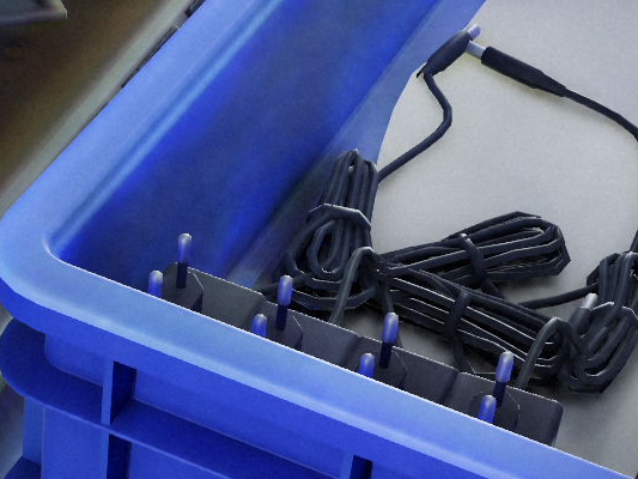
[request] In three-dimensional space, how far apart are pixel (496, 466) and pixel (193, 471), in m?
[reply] Roughly 0.103 metres.
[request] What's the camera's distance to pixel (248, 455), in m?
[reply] Close to 0.529 metres.
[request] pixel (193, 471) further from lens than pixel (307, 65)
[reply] No.
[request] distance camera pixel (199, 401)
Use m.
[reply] Pixel (199, 401) sits about 0.531 metres away.
